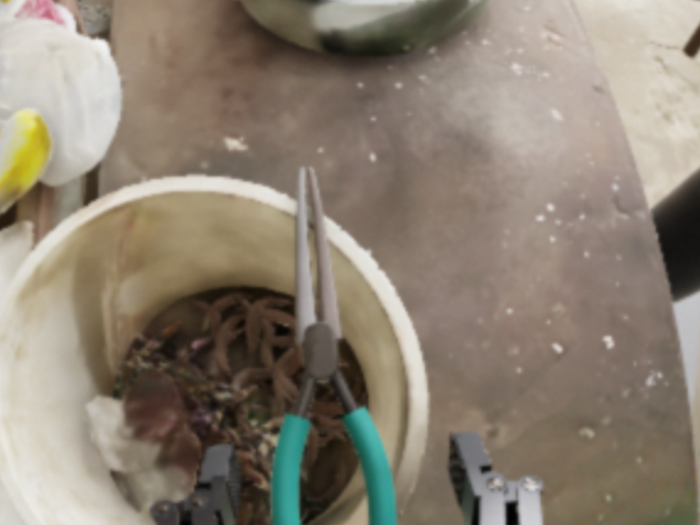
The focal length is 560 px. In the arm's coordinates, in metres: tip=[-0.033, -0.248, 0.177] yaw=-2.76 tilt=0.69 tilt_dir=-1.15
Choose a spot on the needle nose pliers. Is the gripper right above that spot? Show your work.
Needle nose pliers: pixel (315, 337)
Where the gripper would land: (347, 442)
Error right in the picture ~ -0.010 m
Error up in the picture ~ 0.046 m
Picture right, in the arm's axes = (cos(yaw), sin(yaw)) = (cos(-2.76), sin(-2.76)) = (-0.928, -0.372)
Picture up, in the arm's axes = (-sin(yaw), cos(yaw)) = (0.372, -0.928)
Move = error right * picture right + error up * picture up = -0.010 * (-0.928, -0.372) + 0.046 * (0.372, -0.928) = (0.026, -0.039) m
Target = tip + move = (-0.033, -0.248) + (0.026, -0.039) = (-0.007, -0.287) m
Distance to move = sqrt(0.026**2 + (-0.039)**2) = 0.047 m
Lined up (within 0.02 m)? 0.047 >= 0.02, so no
